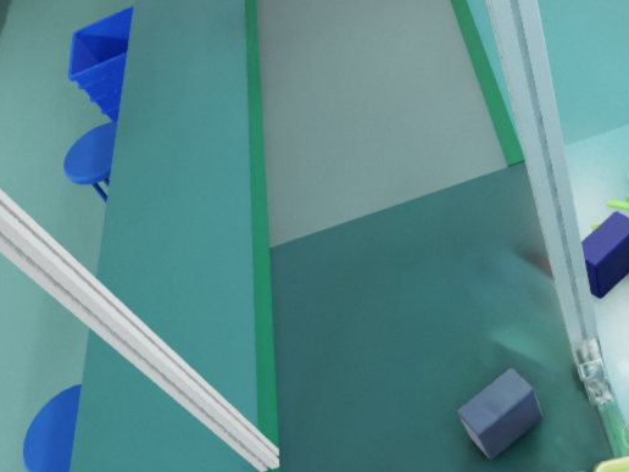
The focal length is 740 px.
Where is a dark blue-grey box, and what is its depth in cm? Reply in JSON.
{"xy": [501, 403], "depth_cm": 125.2}
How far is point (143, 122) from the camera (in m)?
2.250
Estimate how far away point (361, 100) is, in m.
2.000
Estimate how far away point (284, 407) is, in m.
1.513
